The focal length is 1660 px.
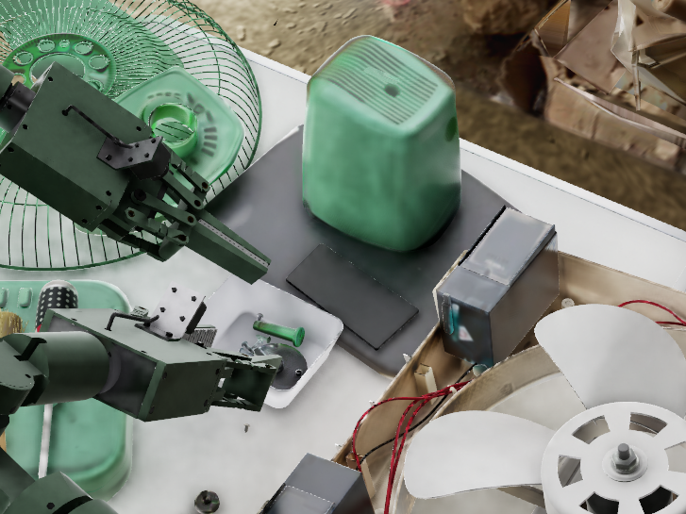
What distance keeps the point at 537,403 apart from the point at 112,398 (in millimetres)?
399

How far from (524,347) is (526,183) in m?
0.225

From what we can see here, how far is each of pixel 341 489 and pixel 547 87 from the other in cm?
129.0

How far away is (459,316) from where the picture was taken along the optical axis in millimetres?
1240

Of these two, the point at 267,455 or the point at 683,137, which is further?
the point at 683,137

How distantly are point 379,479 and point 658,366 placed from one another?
0.223 metres

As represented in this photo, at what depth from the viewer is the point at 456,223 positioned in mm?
1422

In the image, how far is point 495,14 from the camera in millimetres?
2422

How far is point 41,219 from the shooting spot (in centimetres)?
144.8

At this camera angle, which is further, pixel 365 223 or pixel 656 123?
pixel 656 123

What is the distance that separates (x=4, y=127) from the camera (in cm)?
126.3

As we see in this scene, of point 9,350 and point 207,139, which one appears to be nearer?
point 9,350

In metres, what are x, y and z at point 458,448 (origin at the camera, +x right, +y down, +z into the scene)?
(0.078, 0.130, 1.127)

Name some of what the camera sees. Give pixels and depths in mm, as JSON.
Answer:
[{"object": "small black cover plate", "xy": [366, 319], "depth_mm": 1350}, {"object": "green fan motor housing", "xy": [378, 147], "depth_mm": 1335}, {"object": "dark grey rectangular box", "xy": [493, 299], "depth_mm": 1222}, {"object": "green wire fan guard", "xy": [25, 69], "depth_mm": 1481}]

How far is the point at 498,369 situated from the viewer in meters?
1.227

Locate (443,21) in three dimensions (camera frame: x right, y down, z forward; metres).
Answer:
(0.148, -0.345, 2.433)

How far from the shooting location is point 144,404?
41.07 inches

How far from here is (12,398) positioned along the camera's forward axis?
0.922 m
